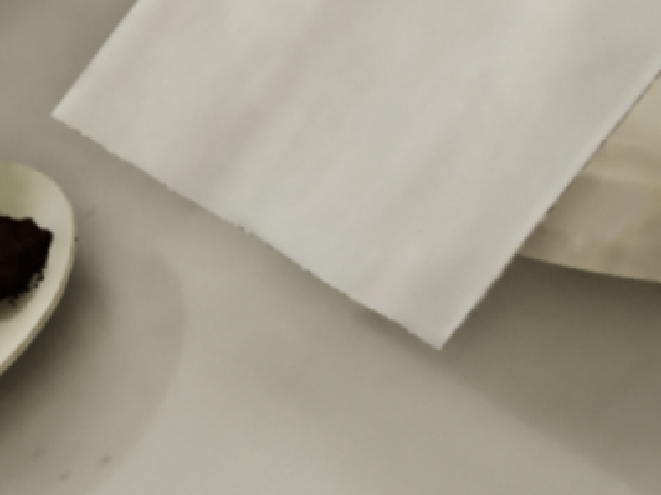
How much distance separates the camera from the white folded napkin near (394, 57)? Answer in a sentence.
It's roughly 349mm from the lens.

depth of the surface at (225, 492)
Answer in a sentence.
The depth is 348mm.

Looking at this photo, what's the depth of the surface at (22, 474)? Tell me briefly.
Somewhere near 360mm.

Tell me how far into the scene the surface at (368, 166) sits, measured from the camera. Answer in a sentence.
I'd estimate 342mm.

Give me the range from the camera to the surface at (112, 89). Answer in a sentence.
I'd say 371mm.

Tell me how far it is between the white folded napkin near (394, 57) and the surface at (32, 248). Answer in a sentence.
I get 60mm.

In the actual world, the surface at (225, 492) is how far from the surface at (96, 383)? Tell me briefly.
Best guess: 29mm.

how far is the surface at (368, 166) from the surface at (343, 25) in real life
Answer in a sentence.
The distance is about 23mm.

